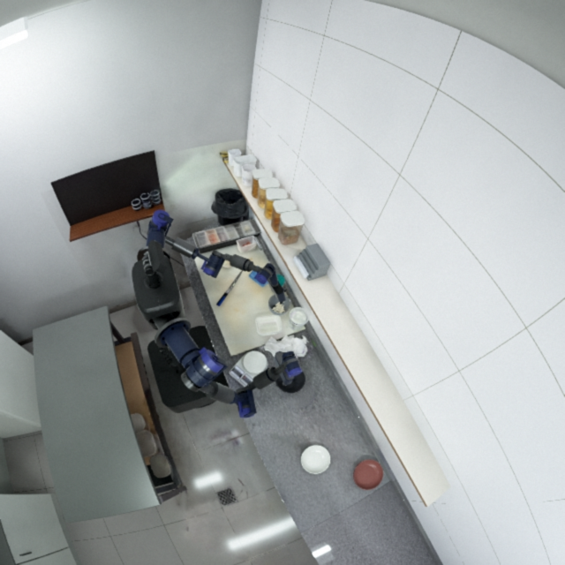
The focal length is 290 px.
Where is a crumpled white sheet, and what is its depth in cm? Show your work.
Location: (289, 343)
Endpoints: (265, 344), (307, 347)
Span in the image = sqrt((307 - 265)^2 + (347 - 344)^2) = 42 px
Actual span ≈ 25.5 cm
Depth = focal length * actual span / span in the image = 290 * 25.5 / 42 = 176.1 cm
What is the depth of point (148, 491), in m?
1.176
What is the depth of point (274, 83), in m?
1.327
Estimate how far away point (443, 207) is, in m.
0.733
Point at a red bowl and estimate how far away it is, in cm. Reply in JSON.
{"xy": [365, 469], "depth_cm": 138.4}
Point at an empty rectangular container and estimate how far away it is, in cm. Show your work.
Location: (272, 327)
Endpoints: (256, 327), (281, 323)
Span in the image = sqrt((281 - 256)^2 + (327 - 323)^2) = 25 px
Actual span ≈ 15.7 cm
Depth = focal length * actual span / span in the image = 290 * 15.7 / 25 = 182.1 cm
